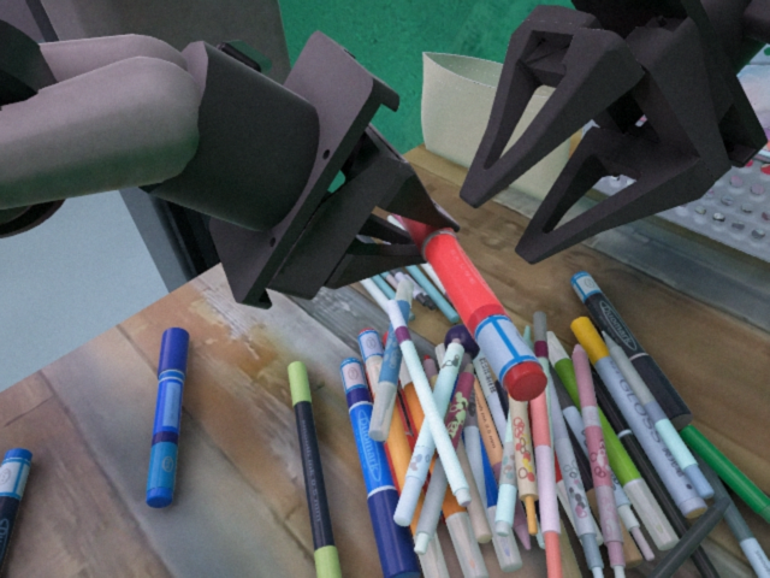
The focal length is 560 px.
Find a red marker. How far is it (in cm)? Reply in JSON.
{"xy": [443, 255], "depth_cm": 25.2}
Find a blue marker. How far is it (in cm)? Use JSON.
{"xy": [178, 361], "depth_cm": 40.1}
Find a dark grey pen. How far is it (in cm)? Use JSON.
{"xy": [677, 556], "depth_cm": 28.3}
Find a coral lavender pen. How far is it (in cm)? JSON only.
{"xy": [546, 514], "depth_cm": 27.6}
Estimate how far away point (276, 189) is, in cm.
20.1
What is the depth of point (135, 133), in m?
0.165
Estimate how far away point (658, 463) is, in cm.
32.4
